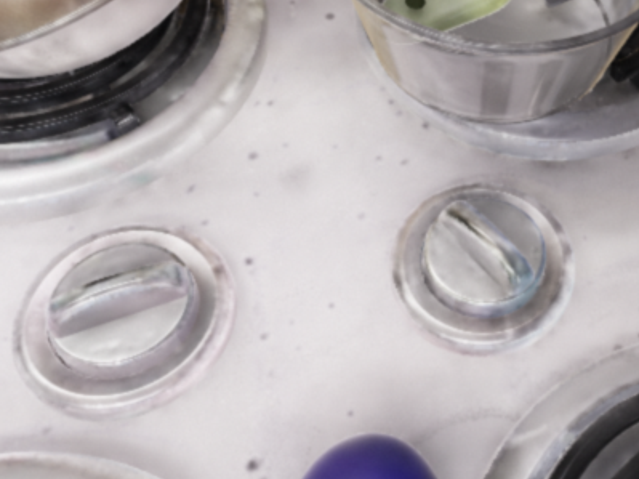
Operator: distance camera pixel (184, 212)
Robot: ~26.9 cm
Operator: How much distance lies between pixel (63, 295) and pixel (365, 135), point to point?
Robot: ~9.4 cm
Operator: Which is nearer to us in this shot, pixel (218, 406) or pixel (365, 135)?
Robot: pixel (218, 406)
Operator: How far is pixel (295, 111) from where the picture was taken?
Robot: ~28.4 cm
